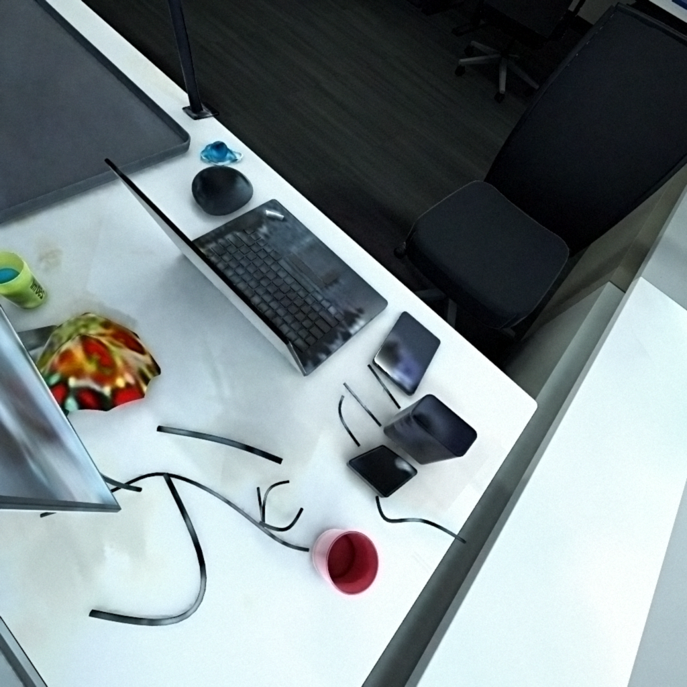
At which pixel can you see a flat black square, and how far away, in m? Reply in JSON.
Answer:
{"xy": [384, 467], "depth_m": 0.545}

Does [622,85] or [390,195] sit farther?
[390,195]

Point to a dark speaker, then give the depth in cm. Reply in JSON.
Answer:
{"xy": [426, 420], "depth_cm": 48.2}

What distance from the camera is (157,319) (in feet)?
1.98

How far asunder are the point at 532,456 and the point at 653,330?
580 mm

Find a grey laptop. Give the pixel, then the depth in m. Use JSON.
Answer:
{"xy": [301, 309], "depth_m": 0.650}

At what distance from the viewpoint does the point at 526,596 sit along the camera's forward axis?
65.3 cm

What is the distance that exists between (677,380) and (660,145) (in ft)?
2.25

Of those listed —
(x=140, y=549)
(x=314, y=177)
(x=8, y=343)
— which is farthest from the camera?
(x=314, y=177)

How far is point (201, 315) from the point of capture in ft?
2.04

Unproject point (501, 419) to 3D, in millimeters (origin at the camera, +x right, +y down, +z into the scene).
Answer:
(294, 142, 657)

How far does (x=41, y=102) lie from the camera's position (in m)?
0.76

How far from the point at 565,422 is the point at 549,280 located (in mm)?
577

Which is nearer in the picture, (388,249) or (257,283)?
(257,283)

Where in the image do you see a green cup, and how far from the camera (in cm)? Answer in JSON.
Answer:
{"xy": [12, 289], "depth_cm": 51.4}

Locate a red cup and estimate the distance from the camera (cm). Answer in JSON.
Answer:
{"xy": [333, 547], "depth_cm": 50.4}

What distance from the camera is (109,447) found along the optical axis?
0.50 meters

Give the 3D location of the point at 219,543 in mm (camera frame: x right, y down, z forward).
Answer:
(-169, 273, 482)

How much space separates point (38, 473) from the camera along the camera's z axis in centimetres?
26.3

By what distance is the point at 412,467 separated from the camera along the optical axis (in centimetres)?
55.3

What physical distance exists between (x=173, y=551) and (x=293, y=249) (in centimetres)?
53.7

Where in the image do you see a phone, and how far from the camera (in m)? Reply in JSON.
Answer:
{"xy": [413, 341], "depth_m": 0.681}

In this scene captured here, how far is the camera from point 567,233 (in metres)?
1.38
